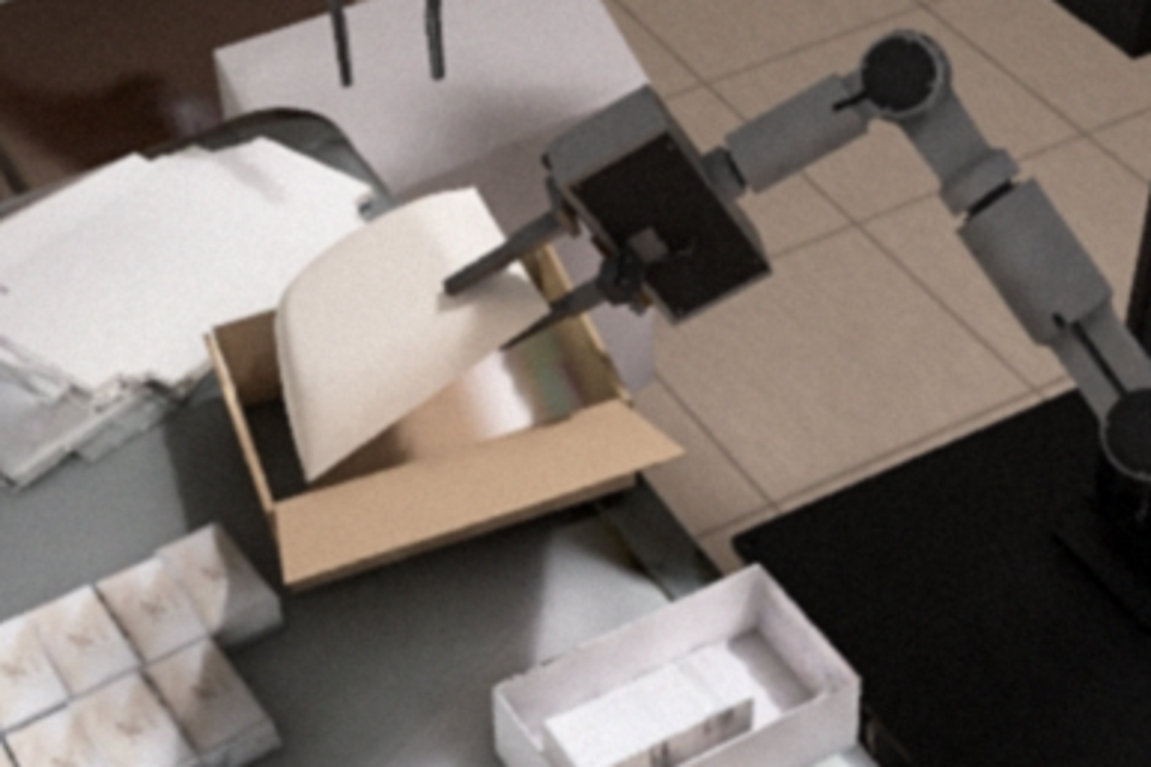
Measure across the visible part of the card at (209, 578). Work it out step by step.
True span: about 5.1 cm
Opposite edges: (185, 596), (244, 554)
Apparent span = sqrt((244 - 185)^2 + (596 - 554)^2) = 72 px
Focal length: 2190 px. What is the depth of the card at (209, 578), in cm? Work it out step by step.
Distance from the camera = focal length * true span / apparent span = 2190 * 5.1 / 72 = 155.1 cm
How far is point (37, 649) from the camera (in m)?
1.472
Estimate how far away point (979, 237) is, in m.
1.380
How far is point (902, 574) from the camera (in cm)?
229.3
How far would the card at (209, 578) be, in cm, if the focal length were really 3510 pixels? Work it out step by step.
Distance from the camera = focal length * true span / apparent span = 3510 * 5.1 / 72 = 248.6 cm
